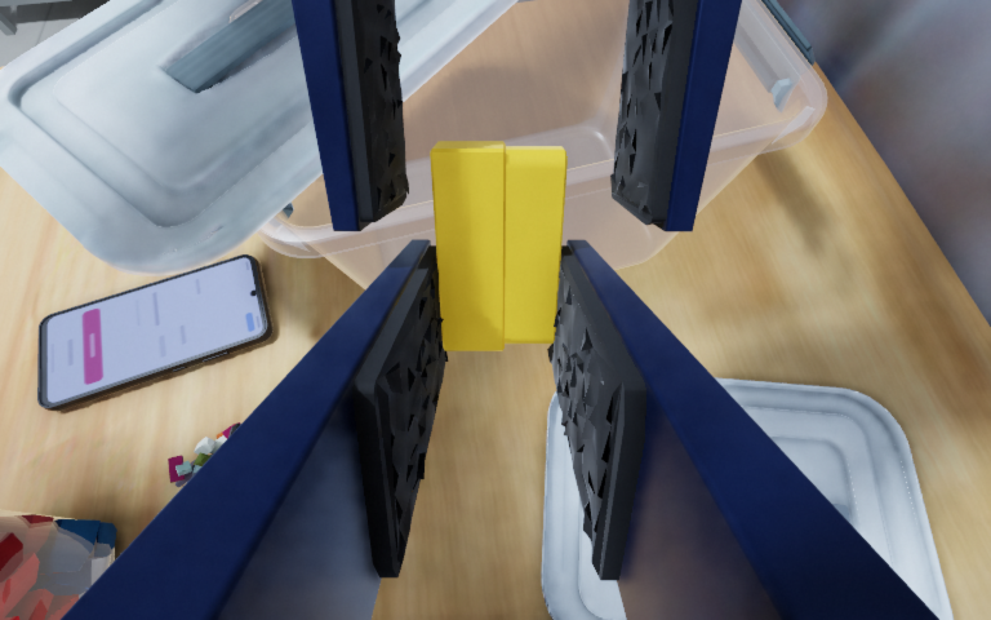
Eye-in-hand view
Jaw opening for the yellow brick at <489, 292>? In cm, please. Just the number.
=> 2.1
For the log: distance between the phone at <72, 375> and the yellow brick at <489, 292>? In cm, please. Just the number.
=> 40.8
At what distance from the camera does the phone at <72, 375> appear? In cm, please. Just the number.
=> 33.7
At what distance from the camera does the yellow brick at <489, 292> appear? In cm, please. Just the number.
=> 8.1
